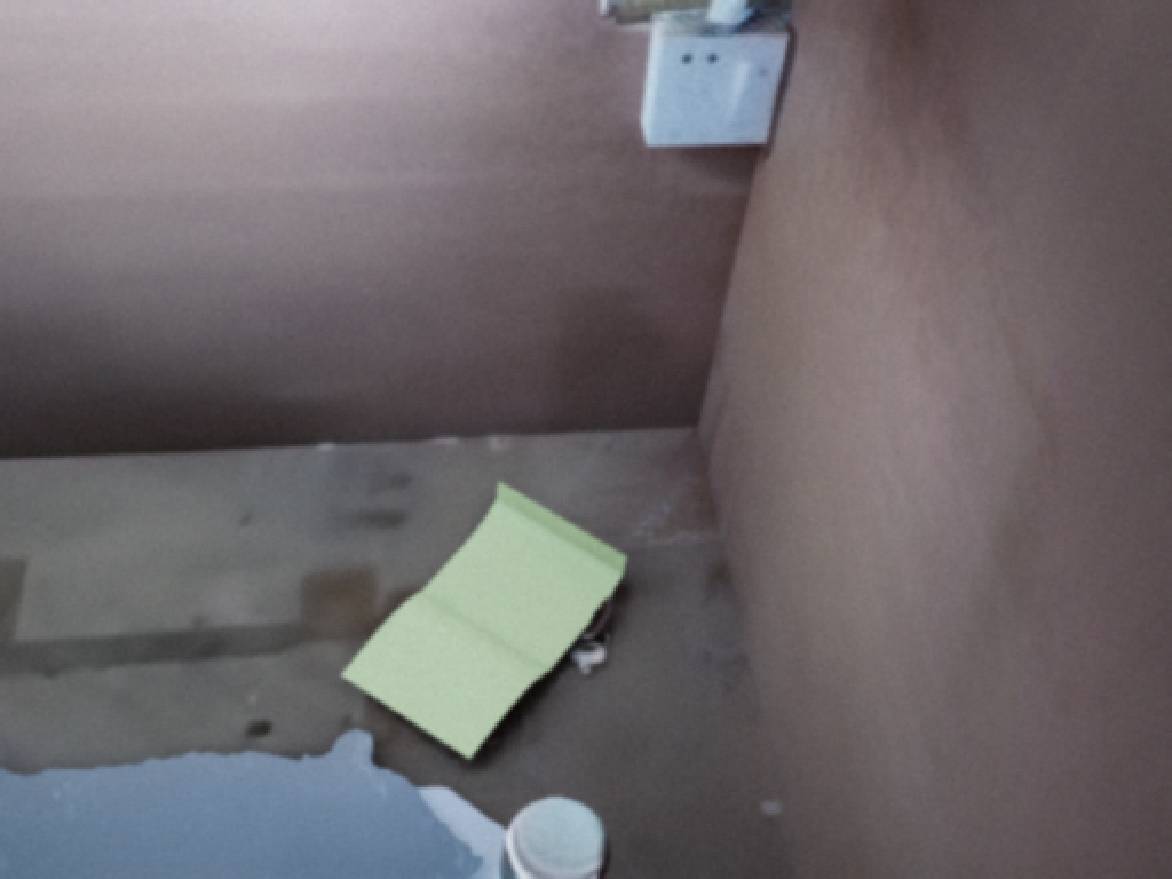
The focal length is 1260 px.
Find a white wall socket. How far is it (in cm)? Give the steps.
Location: (729, 99)
Endpoints: (645, 77), (780, 77)
Size in the image = 780 − 645 = 135 px
Physical size ≈ 9.0 cm
Distance = focal length × physical size ÷ size in the image = 1260 × 9.0 ÷ 135 = 84.0 cm
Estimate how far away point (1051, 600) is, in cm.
51.2
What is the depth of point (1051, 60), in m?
0.496
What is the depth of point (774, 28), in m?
0.815
